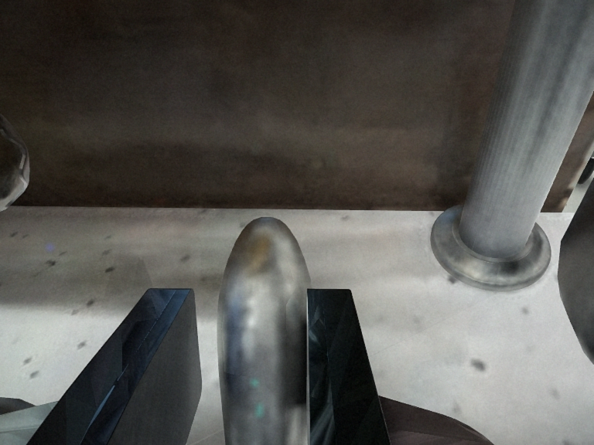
Work out how far pixel [240, 411] is from the camera's viewpoint. A rough figure will do.

The depth is 3 inches.

Pixel [570, 16] — depth? A rough figure will do.

4 inches.

Which one is closer to the lens, pixel [287, 405] or pixel [328, 426], in this image?

Pixel [328, 426] is nearer.

How far back from the lens is pixel [303, 267]? A rough figure will do.

About 3 inches from the camera.

Is pixel [571, 57] further back in the scene than pixel [148, 365]? Yes or no?

Yes.

